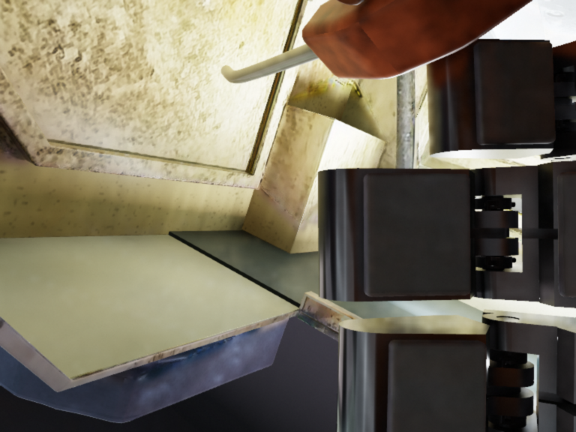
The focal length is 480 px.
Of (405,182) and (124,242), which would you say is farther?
(124,242)

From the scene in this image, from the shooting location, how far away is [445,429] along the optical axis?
95mm

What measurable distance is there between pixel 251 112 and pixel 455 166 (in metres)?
0.517

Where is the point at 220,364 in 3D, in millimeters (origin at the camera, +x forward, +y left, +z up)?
(629, 88, -196)

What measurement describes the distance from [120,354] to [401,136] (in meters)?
0.781

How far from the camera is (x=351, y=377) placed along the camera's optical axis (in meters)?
0.099

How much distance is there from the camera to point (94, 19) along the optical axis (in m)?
0.630

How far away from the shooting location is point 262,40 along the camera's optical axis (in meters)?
0.906

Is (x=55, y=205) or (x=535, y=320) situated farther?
(x=55, y=205)

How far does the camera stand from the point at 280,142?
1.019 meters

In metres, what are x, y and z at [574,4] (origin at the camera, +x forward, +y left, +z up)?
(0.357, -0.215, 0.159)

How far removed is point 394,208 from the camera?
0.100 meters

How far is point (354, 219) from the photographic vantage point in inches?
4.02

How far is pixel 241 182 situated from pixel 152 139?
0.788ft

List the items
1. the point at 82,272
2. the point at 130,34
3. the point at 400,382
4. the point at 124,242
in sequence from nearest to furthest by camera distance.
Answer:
the point at 400,382
the point at 82,272
the point at 130,34
the point at 124,242

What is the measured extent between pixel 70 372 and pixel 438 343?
40.1 centimetres

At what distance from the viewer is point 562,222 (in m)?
0.100

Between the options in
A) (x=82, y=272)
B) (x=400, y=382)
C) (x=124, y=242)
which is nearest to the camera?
(x=400, y=382)

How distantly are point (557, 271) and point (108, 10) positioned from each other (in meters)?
0.679

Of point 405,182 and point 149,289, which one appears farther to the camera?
point 149,289

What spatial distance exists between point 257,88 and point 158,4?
28.3cm

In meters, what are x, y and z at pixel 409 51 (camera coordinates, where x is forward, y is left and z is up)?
(0.116, -0.029, 0.040)

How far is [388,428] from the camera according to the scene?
0.314ft
